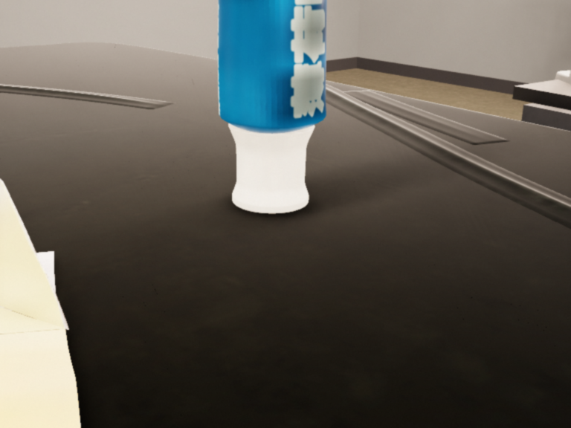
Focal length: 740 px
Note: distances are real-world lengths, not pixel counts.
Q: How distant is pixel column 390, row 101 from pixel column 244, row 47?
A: 22.3 centimeters
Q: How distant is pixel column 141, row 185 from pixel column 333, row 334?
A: 12.7 centimeters
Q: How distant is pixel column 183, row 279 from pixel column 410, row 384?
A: 7.2 centimeters
